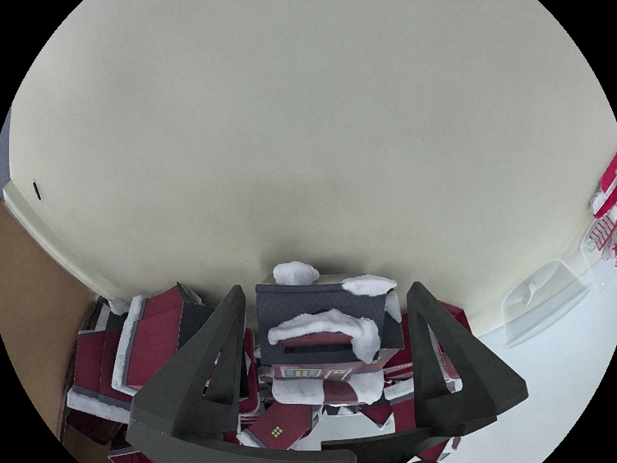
The z-distance from the camera to the dark red house at (x=336, y=351) is 100 millimetres.
By my estimate, the clear plastic bowl at (x=536, y=304) is 133 millimetres from the camera.
From the lens, the surface at (x=302, y=373) is about 126 millimetres away.
From the viewpoint of this photo, the surface at (x=407, y=232) is 115 millimetres away.
Straight-line distance, the surface at (x=94, y=268) to the clear plastic bowl at (x=536, y=304): 439 millimetres.
Out of the surface at (x=173, y=393) and the surface at (x=94, y=268), the one further from the camera is the surface at (x=94, y=268).
Looking through the camera, the surface at (x=389, y=325) is about 122 millimetres away.
The estimated depth of the surface at (x=101, y=379) from the camera is 96 millimetres.
